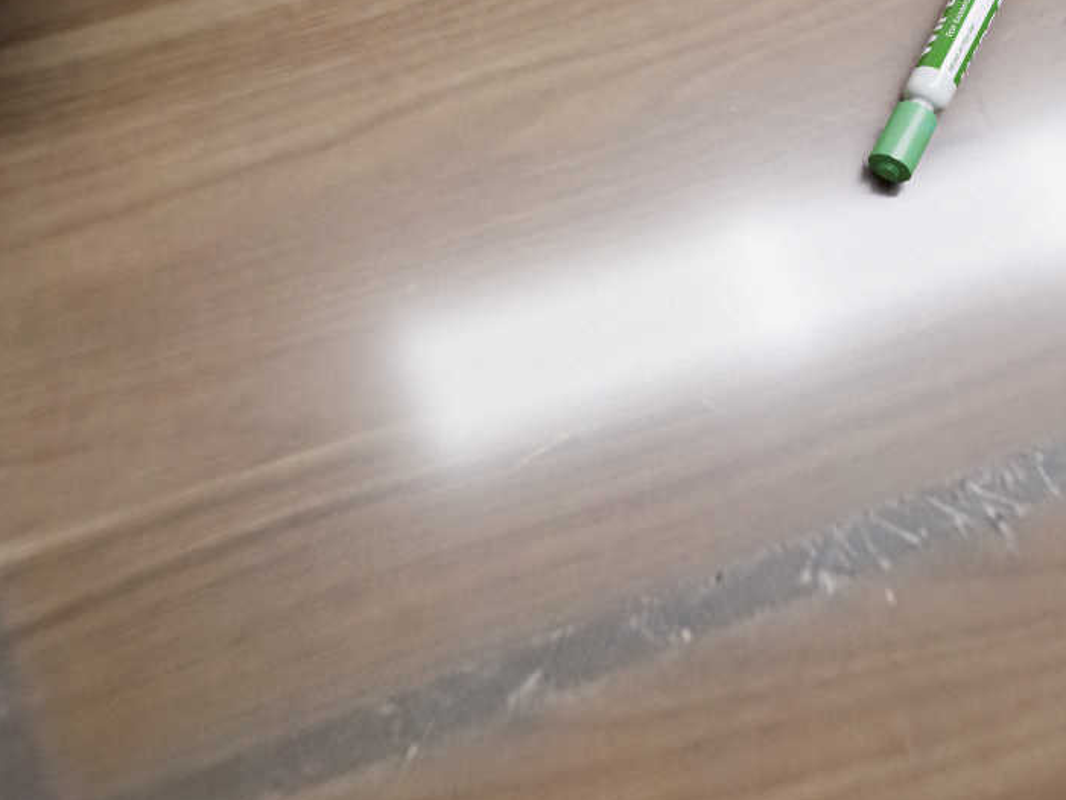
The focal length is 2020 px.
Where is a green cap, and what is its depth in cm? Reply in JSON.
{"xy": [907, 151], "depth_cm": 71.4}
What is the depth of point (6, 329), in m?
0.67
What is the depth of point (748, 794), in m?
0.63
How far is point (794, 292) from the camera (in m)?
0.70
